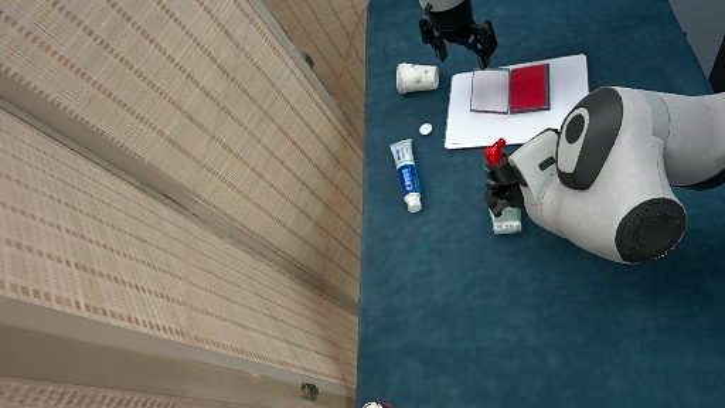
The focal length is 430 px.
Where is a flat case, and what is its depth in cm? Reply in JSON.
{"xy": [492, 92], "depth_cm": 97.1}
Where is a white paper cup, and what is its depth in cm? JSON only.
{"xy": [424, 82], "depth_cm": 103.3}
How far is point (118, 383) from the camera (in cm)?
42.9
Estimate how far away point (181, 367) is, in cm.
48.9
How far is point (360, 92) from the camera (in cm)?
177.3
